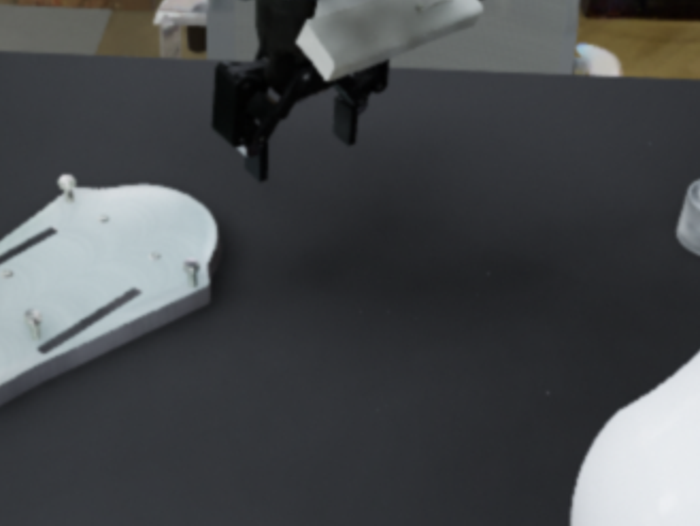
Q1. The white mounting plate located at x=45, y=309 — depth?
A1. 105.4 centimetres

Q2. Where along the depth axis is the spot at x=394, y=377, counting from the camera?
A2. 103.5 centimetres

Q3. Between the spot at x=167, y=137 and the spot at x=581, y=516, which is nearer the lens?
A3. the spot at x=581, y=516

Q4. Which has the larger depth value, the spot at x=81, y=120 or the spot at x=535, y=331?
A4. the spot at x=81, y=120

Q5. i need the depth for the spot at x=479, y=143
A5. 127.9 centimetres

